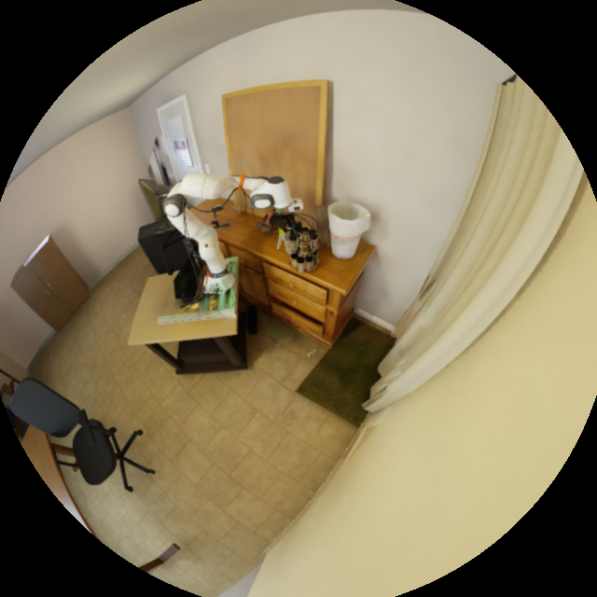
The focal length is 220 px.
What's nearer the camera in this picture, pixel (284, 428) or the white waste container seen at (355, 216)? the white waste container seen at (355, 216)
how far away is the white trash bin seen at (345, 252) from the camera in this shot 1.31 m
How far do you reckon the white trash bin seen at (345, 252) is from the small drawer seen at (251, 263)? 0.76 m
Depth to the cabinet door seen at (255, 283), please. 1.90 m
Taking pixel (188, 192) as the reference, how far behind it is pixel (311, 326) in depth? 1.01 m
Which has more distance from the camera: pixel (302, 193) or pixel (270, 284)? pixel (270, 284)
